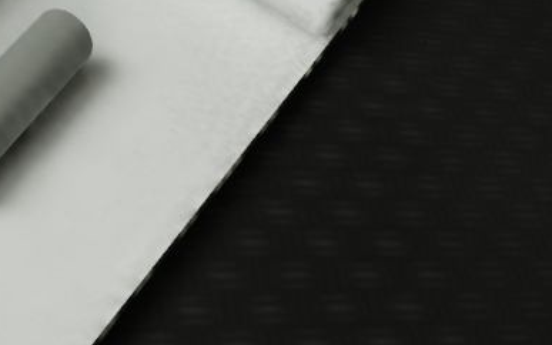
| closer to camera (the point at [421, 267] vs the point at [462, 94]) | the point at [421, 267] |
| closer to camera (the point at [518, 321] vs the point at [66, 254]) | the point at [66, 254] |
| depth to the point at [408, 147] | 26.2 cm |
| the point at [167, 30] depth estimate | 25.0 cm |
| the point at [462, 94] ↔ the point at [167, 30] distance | 8.3 cm |
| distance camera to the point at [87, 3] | 24.7 cm |
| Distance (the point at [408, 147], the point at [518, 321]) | 5.2 cm |
